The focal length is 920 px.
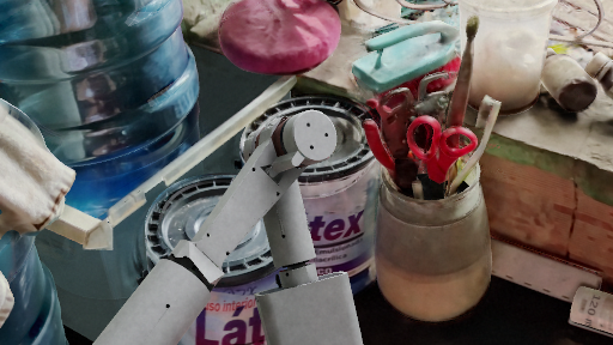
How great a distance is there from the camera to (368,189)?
107.3cm

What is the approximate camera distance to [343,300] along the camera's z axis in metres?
0.848

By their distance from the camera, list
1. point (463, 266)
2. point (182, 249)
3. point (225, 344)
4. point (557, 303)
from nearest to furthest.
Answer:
point (182, 249) < point (225, 344) < point (463, 266) < point (557, 303)

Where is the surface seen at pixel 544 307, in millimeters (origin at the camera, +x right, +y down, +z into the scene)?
(287, 162, 1114)

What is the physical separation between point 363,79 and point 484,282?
27.8 centimetres

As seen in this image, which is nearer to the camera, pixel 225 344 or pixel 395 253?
pixel 225 344

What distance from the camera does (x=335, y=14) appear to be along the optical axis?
1237 mm

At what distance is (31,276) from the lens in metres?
0.924

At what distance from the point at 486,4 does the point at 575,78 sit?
13.9 centimetres

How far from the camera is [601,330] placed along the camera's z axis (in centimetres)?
106.7

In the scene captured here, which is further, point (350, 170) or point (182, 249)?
point (350, 170)

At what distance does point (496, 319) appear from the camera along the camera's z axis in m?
1.107

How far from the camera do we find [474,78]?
1073mm

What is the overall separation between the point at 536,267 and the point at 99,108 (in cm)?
55.7

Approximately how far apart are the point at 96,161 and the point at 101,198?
2.46 inches

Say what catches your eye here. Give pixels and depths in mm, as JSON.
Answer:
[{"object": "small bottle", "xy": [570, 84], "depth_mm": 1056}]

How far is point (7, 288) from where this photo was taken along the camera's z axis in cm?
85.2

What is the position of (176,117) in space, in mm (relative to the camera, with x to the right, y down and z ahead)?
(-147, -62, 1047)
